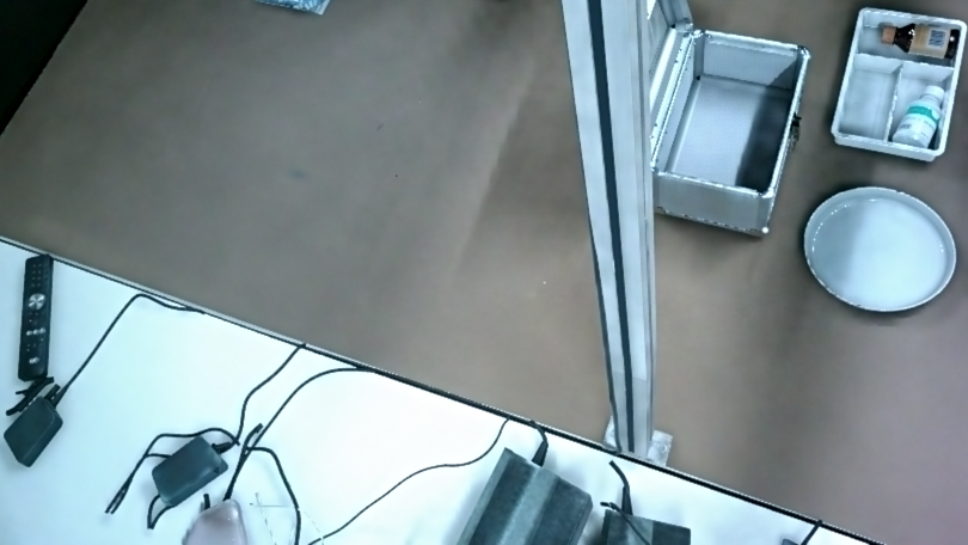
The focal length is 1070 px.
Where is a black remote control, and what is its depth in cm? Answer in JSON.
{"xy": [29, 347], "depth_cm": 167.6}
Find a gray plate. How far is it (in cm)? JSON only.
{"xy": [852, 238], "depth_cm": 145.6}
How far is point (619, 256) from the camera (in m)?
0.90
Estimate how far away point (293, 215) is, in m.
1.70
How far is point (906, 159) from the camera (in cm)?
149.9
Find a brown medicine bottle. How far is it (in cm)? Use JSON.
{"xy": [921, 37], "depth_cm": 154.1}
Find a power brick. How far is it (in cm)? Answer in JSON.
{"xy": [184, 466], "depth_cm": 149.5}
